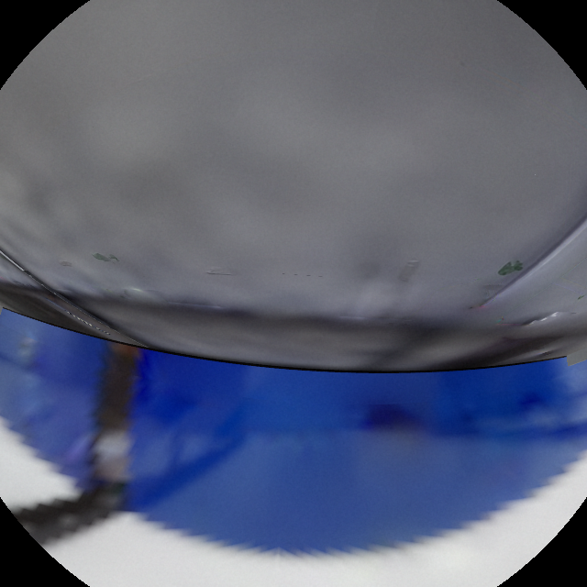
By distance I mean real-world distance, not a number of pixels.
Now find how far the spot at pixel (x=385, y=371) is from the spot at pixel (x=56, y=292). 1443 mm.
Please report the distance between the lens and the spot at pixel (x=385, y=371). 1155 mm.
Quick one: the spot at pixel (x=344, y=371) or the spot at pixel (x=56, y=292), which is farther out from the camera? The spot at pixel (x=344, y=371).
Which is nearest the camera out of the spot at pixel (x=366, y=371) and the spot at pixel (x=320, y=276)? The spot at pixel (x=320, y=276).
